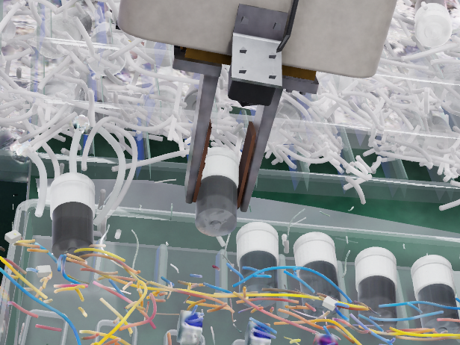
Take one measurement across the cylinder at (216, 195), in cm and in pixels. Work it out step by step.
True size ≈ 5.6 cm
Opposite edges: (214, 236), (219, 147)
Size in pixels = √((219 − 214)² + (236 − 147)²) = 89 px
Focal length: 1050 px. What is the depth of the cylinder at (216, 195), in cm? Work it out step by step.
Distance from the camera = focal length × true size / size in pixels = 1050 × 5.6 / 89 = 66.1 cm
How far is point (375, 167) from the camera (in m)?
0.736
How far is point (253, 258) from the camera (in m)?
0.658
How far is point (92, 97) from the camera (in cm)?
66.0
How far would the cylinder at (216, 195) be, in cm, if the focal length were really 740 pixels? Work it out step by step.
Distance from the camera = focal length × true size / size in pixels = 740 × 5.6 / 89 = 46.6 cm
